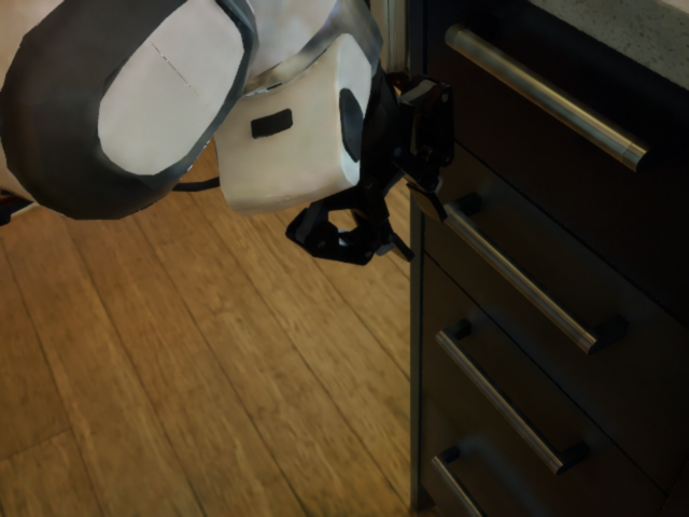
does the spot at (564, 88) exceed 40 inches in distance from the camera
no

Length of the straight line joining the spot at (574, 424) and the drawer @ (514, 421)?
about 1.9 inches

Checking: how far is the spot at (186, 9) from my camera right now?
about 10.2 inches

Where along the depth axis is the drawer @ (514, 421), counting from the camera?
about 25.1 inches

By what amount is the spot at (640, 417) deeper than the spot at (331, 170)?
about 8.4 inches

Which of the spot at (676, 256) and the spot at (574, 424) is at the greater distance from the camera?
the spot at (574, 424)

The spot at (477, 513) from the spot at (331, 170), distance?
about 23.8 inches

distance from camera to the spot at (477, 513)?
about 32.1 inches

